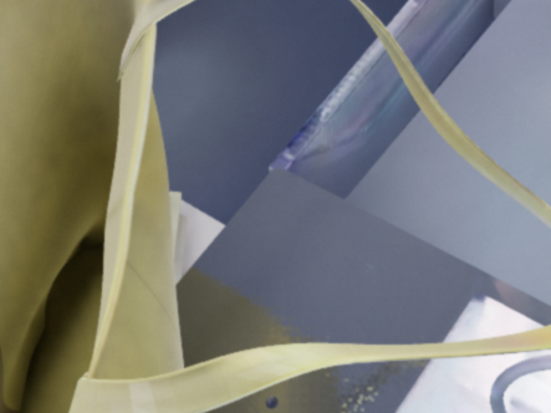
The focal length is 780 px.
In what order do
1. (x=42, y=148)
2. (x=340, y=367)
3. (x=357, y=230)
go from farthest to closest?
(x=357, y=230) → (x=340, y=367) → (x=42, y=148)

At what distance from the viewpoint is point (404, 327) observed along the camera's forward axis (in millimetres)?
548

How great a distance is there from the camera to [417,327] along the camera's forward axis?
1.790 ft

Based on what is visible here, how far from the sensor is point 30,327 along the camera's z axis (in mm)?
593

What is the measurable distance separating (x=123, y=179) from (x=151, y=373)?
108mm

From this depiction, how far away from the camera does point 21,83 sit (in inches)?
17.94

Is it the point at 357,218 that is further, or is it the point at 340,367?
the point at 357,218

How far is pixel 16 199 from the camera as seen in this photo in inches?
18.61

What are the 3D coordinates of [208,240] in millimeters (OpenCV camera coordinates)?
(-89, 46, 1034)

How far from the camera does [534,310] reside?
53.3cm

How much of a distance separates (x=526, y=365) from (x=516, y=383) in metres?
0.27

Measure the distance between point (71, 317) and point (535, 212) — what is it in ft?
1.24

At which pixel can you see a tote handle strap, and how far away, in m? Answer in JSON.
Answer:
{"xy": [144, 393], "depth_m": 0.259}

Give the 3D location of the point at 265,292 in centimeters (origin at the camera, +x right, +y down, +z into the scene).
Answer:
(-0.8, 6.5, 58.8)

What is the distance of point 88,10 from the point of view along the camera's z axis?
17.86 inches

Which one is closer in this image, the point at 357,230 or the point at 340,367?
the point at 340,367

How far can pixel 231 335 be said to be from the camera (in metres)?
0.57

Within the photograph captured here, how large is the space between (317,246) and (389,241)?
0.06 meters
